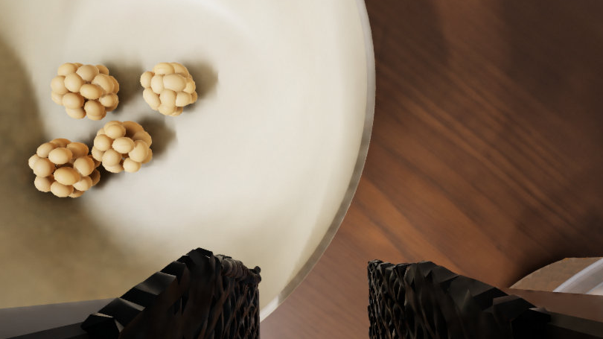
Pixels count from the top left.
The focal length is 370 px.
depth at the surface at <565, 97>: 0.206 metres
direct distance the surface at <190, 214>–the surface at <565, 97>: 0.212 metres
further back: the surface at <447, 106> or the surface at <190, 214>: The surface at <447, 106>
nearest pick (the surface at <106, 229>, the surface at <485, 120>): The surface at <106, 229>
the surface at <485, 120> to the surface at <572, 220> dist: 0.075 metres
